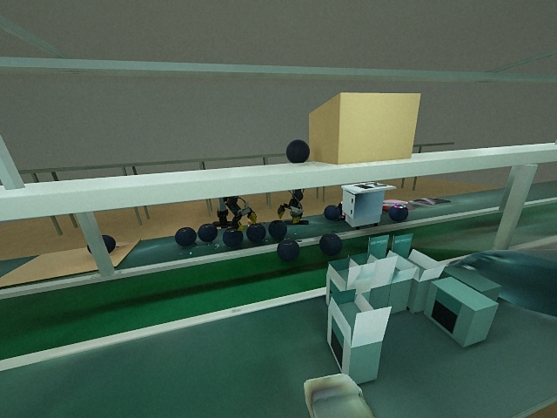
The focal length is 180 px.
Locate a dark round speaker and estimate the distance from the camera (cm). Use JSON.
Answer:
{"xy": [295, 155], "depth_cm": 92.7}

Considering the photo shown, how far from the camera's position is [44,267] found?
106.1 centimetres

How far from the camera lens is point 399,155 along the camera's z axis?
31.99 inches

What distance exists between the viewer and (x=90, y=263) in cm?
107.7

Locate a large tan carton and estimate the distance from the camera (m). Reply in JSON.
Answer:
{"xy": [335, 124], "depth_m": 0.734}

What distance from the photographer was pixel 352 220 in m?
1.294

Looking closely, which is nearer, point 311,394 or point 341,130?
point 311,394

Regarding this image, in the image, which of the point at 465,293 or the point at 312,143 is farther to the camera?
the point at 312,143

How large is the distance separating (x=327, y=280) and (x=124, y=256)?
1.208 meters

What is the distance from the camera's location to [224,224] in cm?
155.3

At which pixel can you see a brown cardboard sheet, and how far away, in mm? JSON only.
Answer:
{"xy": [23, 276], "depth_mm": 990}

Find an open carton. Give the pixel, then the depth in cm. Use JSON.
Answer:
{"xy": [425, 276], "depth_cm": 60.3}

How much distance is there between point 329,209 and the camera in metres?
1.480

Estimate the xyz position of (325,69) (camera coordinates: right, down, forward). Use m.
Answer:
(0.285, -0.854, 1.131)

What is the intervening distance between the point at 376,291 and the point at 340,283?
0.126m

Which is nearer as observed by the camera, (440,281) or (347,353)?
(347,353)

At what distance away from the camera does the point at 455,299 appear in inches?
21.22

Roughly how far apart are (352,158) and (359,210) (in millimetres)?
611

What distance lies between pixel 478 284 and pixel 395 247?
239 mm

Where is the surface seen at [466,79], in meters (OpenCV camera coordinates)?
(1.440, -0.988, 1.413)

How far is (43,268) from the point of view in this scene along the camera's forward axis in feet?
3.453

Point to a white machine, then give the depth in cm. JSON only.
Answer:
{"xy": [370, 205], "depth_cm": 128.5}
